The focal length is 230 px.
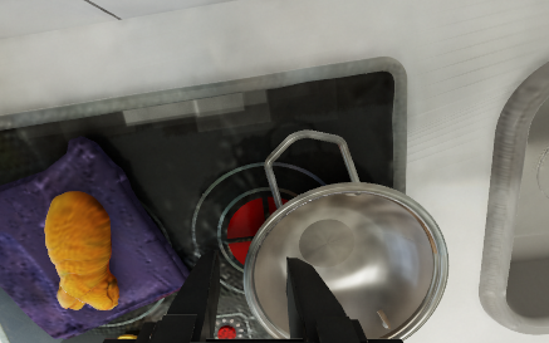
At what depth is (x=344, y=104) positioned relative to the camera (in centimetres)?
12.3

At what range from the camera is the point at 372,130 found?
0.421 feet

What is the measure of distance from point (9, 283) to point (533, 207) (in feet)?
1.27

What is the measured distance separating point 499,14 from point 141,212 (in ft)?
0.68

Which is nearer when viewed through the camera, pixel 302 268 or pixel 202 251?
pixel 302 268

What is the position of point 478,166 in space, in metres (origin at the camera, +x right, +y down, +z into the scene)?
(0.114, -0.004, 0.144)

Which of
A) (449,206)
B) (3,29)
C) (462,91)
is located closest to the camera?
(3,29)

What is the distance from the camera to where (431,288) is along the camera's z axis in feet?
0.41

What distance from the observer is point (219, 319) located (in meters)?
0.16

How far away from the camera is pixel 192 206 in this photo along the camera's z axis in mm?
134

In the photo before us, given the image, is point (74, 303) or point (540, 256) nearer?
point (74, 303)

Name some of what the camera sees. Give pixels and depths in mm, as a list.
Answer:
- purple folded cloth (3,248): 122 mm
- orange toy (69,226): 108 mm

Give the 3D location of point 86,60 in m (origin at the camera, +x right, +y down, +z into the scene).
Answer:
(-0.097, -0.057, 0.108)

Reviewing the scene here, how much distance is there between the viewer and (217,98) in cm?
11.6

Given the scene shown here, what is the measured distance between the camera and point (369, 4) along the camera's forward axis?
0.370ft

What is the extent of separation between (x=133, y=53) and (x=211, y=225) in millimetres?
102

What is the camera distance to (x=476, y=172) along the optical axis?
14.6 cm

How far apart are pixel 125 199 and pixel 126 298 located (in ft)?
0.21
